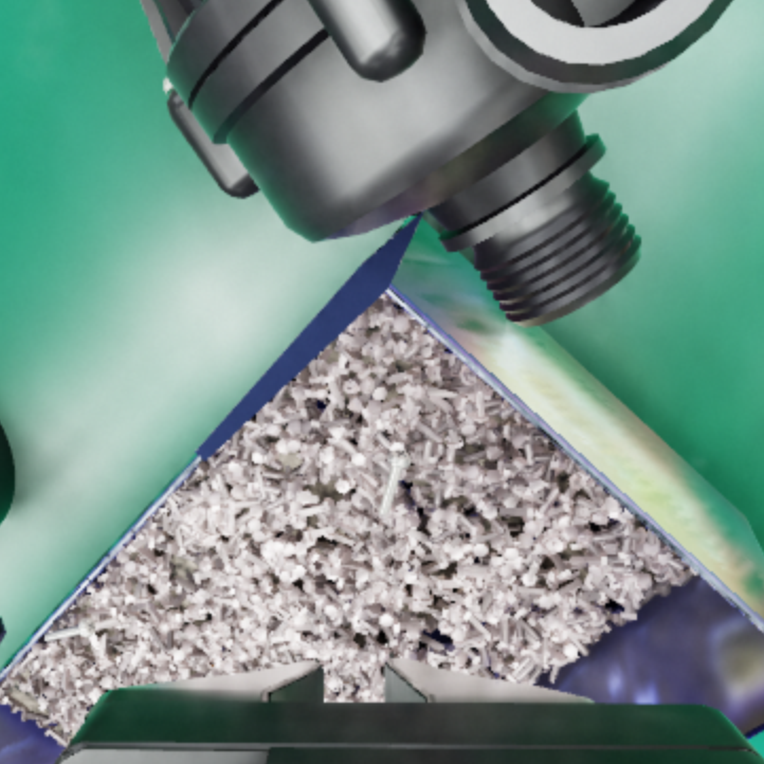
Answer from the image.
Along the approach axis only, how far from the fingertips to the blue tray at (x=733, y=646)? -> 2.2 centimetres
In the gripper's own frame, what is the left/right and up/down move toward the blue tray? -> 8.5 centimetres right, 0.0 centimetres up
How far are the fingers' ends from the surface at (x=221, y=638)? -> 9.4 centimetres
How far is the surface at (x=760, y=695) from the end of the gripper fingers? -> 8.4 centimetres
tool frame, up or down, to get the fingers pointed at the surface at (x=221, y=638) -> down
